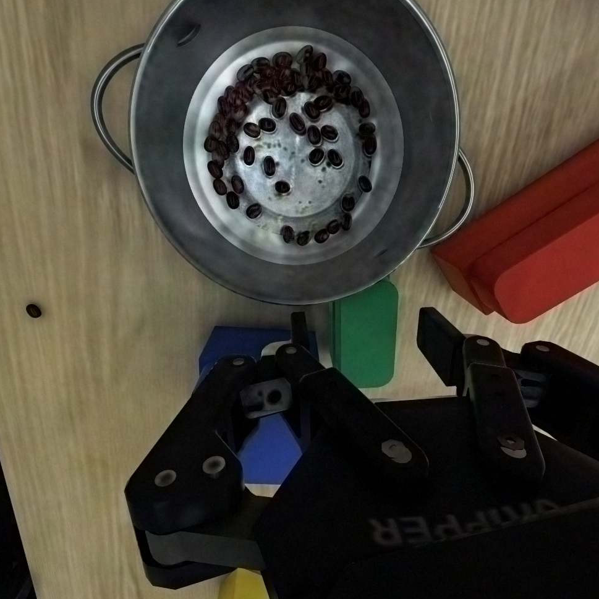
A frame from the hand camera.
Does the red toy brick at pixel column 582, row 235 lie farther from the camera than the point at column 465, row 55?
No
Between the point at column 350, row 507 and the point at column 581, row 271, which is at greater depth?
The point at column 581, row 271
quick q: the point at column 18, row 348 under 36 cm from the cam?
Yes
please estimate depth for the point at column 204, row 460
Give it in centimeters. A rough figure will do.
8 cm
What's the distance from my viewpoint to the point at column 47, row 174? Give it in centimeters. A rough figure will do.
18 cm
